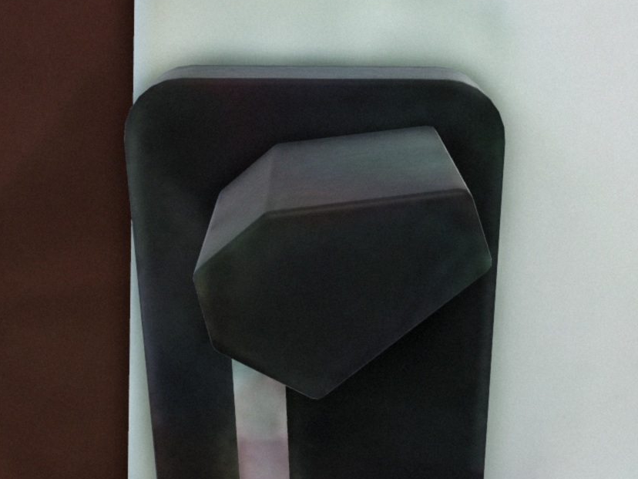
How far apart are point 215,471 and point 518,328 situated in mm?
63

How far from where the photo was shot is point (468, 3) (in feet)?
0.485

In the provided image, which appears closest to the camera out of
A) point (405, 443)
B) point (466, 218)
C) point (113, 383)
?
point (466, 218)

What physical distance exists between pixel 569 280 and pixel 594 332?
1.2cm

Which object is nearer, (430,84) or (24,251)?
(430,84)

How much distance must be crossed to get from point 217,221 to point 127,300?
0.055 m

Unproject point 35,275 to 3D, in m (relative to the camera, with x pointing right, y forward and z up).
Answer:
(-0.055, 0.174, -0.007)

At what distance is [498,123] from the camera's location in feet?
0.461

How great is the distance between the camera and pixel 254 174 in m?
0.135

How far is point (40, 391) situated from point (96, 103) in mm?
62

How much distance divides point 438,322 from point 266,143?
43 millimetres

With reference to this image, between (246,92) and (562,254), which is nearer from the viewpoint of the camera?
(246,92)

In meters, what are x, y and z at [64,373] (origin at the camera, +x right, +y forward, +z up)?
(-0.052, 0.181, -0.027)

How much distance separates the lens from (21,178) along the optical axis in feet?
0.548

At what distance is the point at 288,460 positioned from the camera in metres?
0.162

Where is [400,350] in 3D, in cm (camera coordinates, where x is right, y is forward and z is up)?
(1.4, 15.5, -1.9)

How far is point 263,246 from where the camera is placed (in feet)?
0.365

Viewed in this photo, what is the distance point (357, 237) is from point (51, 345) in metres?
0.093

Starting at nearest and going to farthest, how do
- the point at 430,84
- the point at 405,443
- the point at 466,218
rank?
the point at 466,218
the point at 430,84
the point at 405,443

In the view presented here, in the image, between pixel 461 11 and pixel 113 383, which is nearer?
pixel 461 11

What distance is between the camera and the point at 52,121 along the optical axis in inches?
6.42

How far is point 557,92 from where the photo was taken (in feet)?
0.501

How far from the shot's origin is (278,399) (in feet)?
0.517
